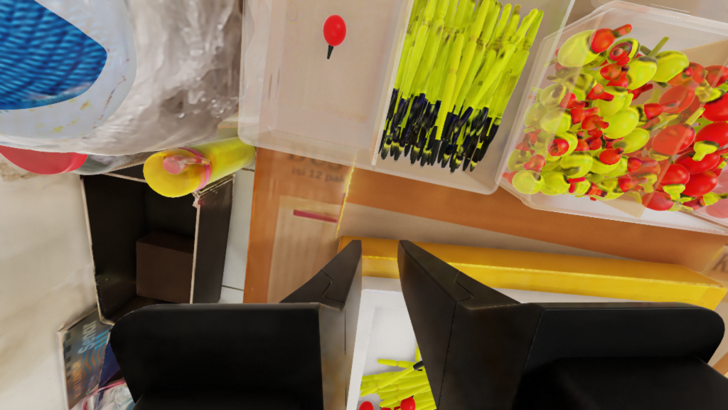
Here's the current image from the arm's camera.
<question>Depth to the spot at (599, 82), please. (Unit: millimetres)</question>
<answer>128 mm</answer>
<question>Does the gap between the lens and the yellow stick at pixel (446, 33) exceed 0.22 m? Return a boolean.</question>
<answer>false</answer>
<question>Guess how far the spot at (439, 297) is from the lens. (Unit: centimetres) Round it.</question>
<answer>7 cm</answer>
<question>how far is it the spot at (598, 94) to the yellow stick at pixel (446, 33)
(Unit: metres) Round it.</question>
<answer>0.08 m</answer>
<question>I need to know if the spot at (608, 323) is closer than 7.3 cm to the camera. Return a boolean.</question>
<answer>true</answer>
